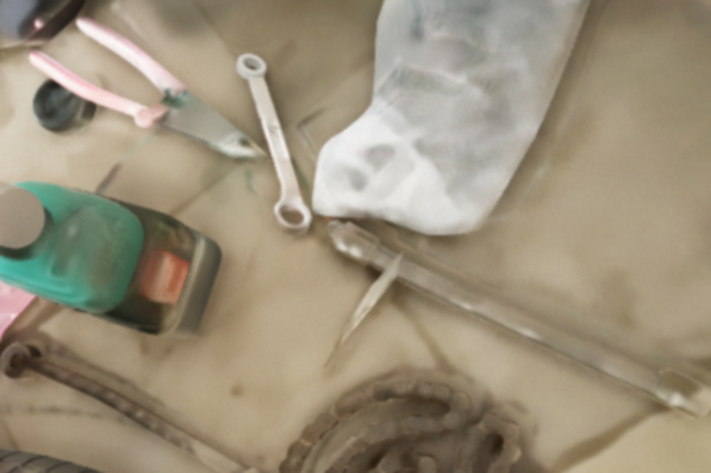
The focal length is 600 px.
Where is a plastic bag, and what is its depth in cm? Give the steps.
Location: (457, 62)
Edge pixels: (375, 57), (540, 125)
Span in the image = √((540 − 375)² + (125 − 57)²) = 178 px
Actual span ≈ 11.7 cm
Depth = focal length × actual span / span in the image = 600 × 11.7 / 178 = 39.4 cm
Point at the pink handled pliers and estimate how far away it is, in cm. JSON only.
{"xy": [169, 111], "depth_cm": 42.2}
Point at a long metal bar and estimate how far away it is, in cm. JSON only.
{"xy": [475, 303], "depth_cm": 36.2}
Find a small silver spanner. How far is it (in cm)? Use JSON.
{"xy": [286, 167], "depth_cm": 40.5}
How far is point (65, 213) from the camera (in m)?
0.334
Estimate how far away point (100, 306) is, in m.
0.346
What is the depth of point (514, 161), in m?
0.358
